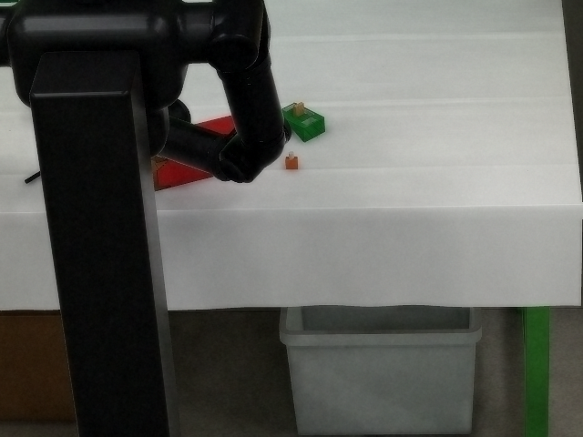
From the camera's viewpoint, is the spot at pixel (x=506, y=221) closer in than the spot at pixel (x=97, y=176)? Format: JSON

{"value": false}

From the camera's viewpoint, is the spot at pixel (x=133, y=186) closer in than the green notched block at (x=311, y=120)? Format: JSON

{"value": true}

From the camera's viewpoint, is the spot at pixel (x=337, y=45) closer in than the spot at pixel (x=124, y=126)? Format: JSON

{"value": false}

